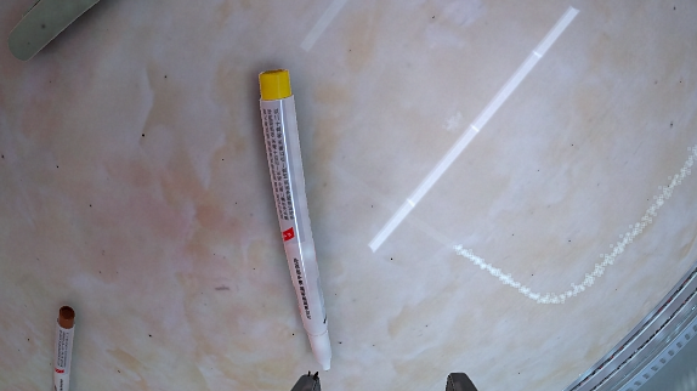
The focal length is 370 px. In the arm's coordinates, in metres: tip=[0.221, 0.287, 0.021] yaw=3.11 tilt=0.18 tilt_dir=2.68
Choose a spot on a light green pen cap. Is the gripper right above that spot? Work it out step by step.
Light green pen cap: at (43, 17)
Where the gripper would land: (360, 268)
Gap right in the image ≈ -0.092 m
Gap up in the image ≈ 0.108 m
Image right, in the arm's axes = (cos(yaw), sin(yaw)) = (cos(3.11), sin(3.11)) = (-1.000, 0.032)
Image up, in the arm's axes = (-sin(yaw), cos(yaw)) = (-0.032, -1.000)
Move = gap right · image right + gap up · image up = -0.092 · (-1.000, 0.032) + 0.108 · (-0.032, -1.000) = (0.089, -0.111) m
New position = tip + move = (0.221, 0.287) + (0.089, -0.111) = (0.310, 0.176) m
Distance to move = √(0.089² + (-0.111)²) = 0.142 m
Lined up (within 0.02 m)? 0.142 ≥ 0.02, so no
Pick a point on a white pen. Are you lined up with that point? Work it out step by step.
White pen: at (278, 147)
Where the gripper would land: (360, 268)
Gap right in the image ≈ -0.023 m
Gap up in the image ≈ 0.055 m
Image right, in the arm's axes = (cos(yaw), sin(yaw)) = (cos(3.11), sin(3.11)) = (-1.000, 0.032)
Image up, in the arm's axes = (-sin(yaw), cos(yaw)) = (-0.032, -1.000)
Move = gap right · image right + gap up · image up = -0.023 · (-1.000, 0.032) + 0.055 · (-0.032, -1.000) = (0.021, -0.056) m
New position = tip + move = (0.221, 0.287) + (0.021, -0.056) = (0.242, 0.231) m
Distance to move = √(0.021² + (-0.056)²) = 0.060 m
Lined up (within 0.02 m)? 0.060 ≥ 0.02, so no
